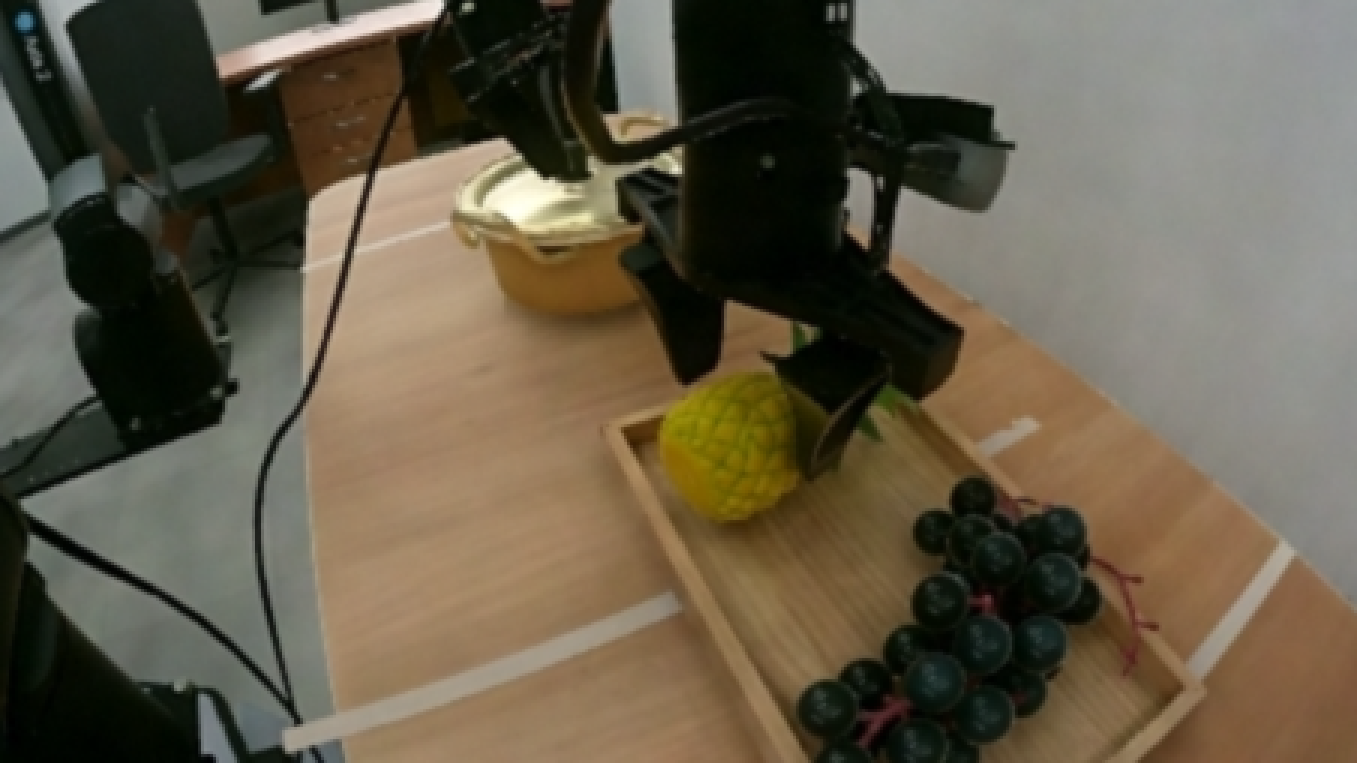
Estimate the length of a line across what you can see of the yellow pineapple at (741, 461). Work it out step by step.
Real size ≈ 5.8 cm
Edges: (703, 384), (764, 507)
Size in the image = sqrt((764 - 703)^2 + (507 - 384)^2) = 137 px
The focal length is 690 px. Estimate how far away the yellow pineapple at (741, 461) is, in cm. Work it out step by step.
Depth = focal length * real size / size in the image = 690 * 5.8 / 137 = 29.2 cm
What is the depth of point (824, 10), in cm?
16.6
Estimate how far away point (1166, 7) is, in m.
0.250
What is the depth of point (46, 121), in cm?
26.2
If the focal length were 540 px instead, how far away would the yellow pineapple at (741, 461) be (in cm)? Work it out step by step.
Depth = focal length * real size / size in the image = 540 * 5.8 / 137 = 22.9 cm
